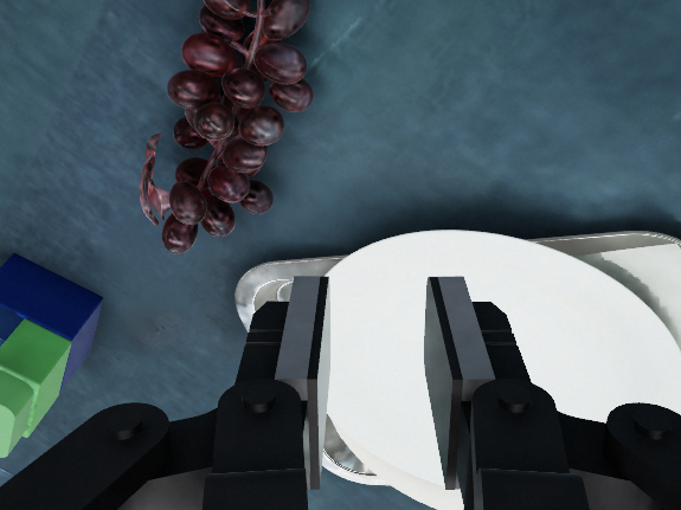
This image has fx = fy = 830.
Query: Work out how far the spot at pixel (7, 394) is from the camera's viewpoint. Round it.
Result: 0.47 meters
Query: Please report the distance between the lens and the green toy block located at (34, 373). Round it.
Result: 0.49 meters
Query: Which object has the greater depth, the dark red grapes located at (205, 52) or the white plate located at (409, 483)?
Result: the white plate
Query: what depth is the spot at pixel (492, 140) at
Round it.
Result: 0.38 meters
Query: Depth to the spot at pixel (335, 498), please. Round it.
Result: 0.61 meters
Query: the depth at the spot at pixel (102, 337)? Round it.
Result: 0.57 meters
